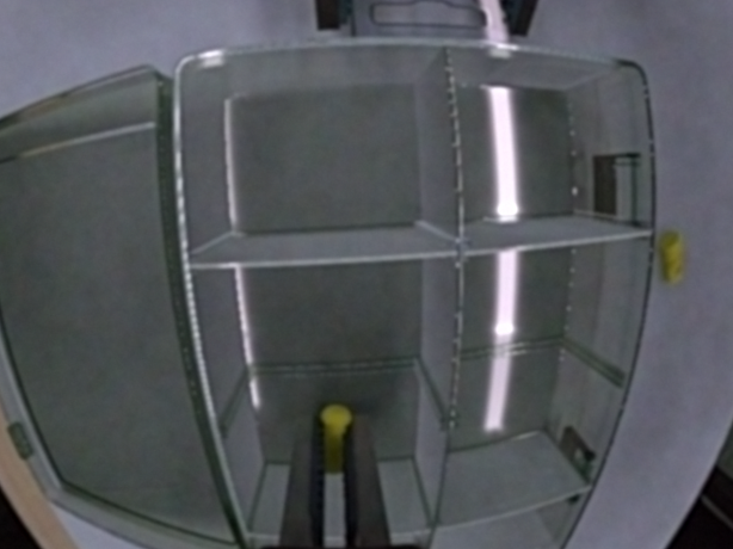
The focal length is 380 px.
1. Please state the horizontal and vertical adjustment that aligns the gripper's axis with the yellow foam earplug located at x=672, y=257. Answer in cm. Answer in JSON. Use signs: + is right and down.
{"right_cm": 14.9, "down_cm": -5.8}
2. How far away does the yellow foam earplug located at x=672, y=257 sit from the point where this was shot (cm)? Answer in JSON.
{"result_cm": 11.5}
